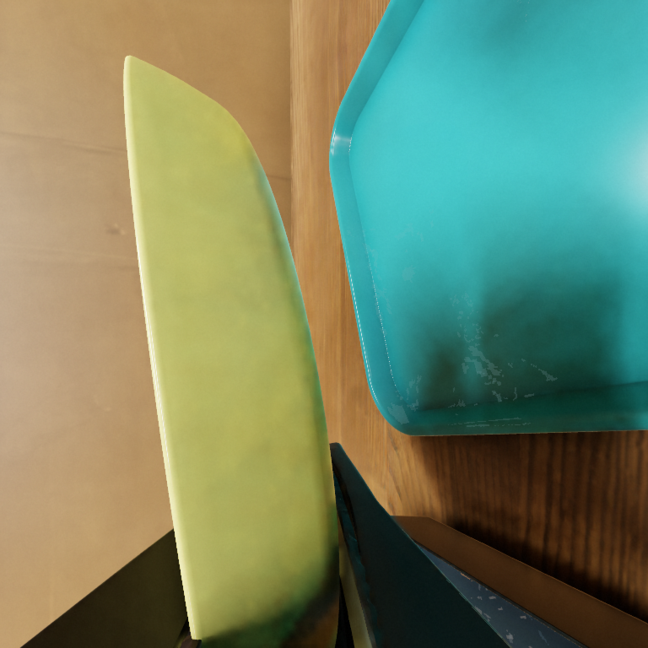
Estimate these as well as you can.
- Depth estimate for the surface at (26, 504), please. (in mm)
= 393
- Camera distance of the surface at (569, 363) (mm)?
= 152
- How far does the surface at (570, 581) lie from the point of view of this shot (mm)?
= 157
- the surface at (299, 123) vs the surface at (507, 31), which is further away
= surface at (299, 123)
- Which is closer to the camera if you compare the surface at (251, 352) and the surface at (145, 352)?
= surface at (251, 352)
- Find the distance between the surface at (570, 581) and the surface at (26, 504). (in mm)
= 528
